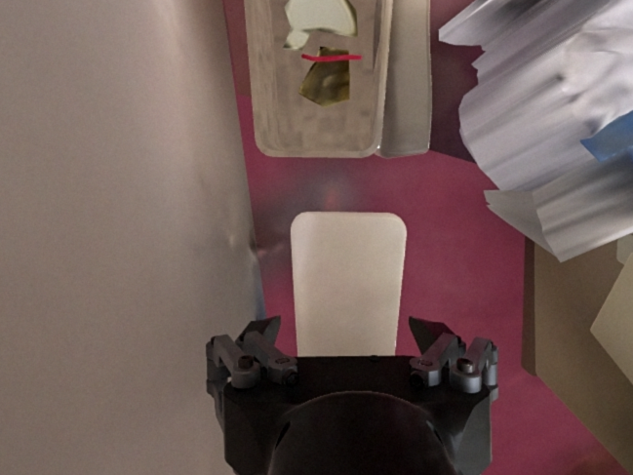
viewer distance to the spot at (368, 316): 9.3 inches
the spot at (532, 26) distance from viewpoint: 6.3 inches
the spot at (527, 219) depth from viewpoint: 6.3 inches
